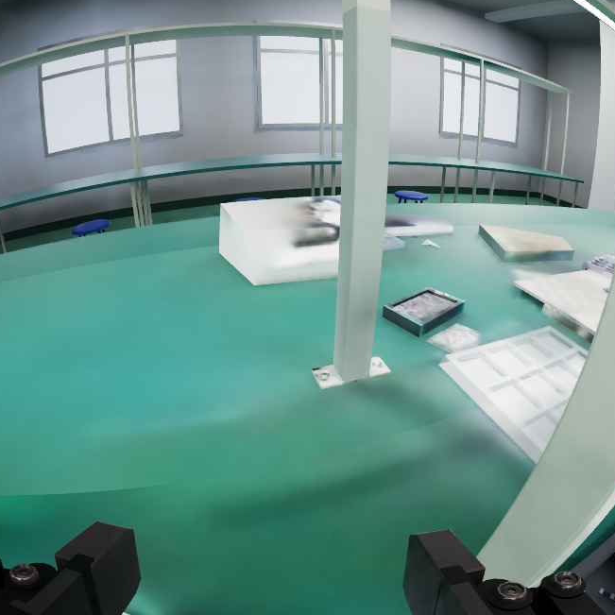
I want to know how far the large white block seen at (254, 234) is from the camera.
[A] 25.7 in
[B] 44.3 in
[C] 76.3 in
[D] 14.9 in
A

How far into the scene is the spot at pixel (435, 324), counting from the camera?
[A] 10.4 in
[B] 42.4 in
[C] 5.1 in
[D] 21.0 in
D

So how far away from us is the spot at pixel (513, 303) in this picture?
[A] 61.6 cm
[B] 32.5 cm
A

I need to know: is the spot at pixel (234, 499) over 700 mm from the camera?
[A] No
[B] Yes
A

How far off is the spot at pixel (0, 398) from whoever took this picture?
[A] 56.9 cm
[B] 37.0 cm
B

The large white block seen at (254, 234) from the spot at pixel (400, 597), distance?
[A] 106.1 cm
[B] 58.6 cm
B

